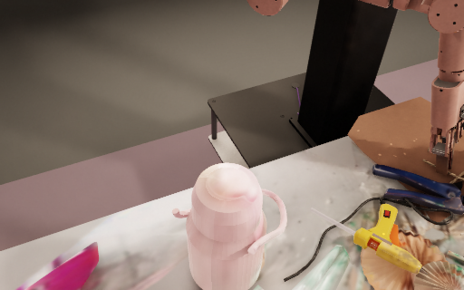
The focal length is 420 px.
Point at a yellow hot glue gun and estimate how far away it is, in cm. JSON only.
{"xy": [383, 246], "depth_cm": 66.1}
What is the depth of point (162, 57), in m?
2.127
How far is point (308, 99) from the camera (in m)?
1.205
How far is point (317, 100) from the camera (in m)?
1.162
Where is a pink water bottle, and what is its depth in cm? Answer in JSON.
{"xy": [248, 257], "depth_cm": 56.1}
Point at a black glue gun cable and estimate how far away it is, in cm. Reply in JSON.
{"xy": [434, 209], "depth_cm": 74.4}
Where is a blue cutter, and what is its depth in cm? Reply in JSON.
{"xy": [439, 195], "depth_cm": 76.7}
